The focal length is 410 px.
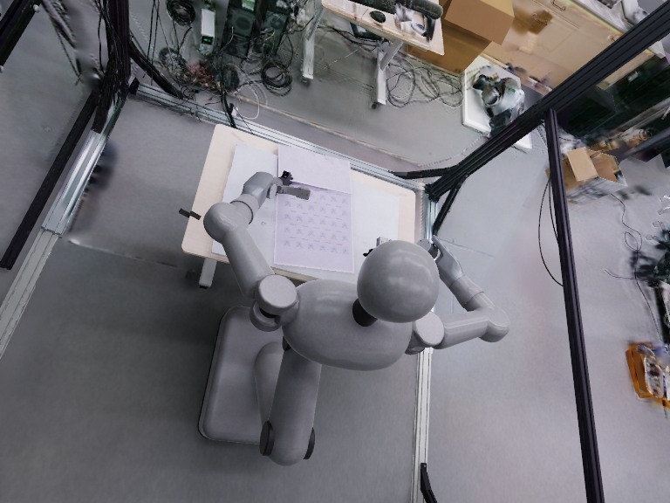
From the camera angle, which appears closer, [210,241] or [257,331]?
[210,241]

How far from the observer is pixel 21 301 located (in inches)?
70.15

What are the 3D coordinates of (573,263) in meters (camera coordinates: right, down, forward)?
(1.030, 0.051, 1.787)

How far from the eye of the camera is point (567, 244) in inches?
71.34

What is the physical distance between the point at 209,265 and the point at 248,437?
0.834 m

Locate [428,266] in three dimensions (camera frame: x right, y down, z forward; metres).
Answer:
(0.208, 0.034, 0.919)

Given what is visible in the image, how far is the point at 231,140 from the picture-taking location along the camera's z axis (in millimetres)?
1762

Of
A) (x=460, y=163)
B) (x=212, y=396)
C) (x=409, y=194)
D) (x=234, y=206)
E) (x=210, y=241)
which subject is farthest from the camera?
(x=460, y=163)

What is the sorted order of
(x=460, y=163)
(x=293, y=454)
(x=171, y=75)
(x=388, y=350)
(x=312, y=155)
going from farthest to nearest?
1. (x=460, y=163)
2. (x=171, y=75)
3. (x=312, y=155)
4. (x=293, y=454)
5. (x=388, y=350)

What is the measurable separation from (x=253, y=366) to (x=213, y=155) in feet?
3.021

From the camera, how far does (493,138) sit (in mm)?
2441

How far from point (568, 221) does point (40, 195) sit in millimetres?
2431

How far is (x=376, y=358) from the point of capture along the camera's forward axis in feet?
3.637

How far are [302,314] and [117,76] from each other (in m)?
1.693

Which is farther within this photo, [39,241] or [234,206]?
[39,241]

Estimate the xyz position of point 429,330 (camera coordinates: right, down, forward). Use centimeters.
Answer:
(27.4, 22.8, 119.7)

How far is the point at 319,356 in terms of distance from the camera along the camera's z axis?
3.539 ft

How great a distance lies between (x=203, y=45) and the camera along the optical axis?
2520mm

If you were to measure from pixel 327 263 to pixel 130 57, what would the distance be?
1.533 meters

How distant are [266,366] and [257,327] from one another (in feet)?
2.276

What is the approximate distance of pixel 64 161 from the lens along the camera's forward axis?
79.93 inches

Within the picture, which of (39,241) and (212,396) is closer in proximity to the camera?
(212,396)

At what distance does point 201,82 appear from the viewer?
247.8 cm
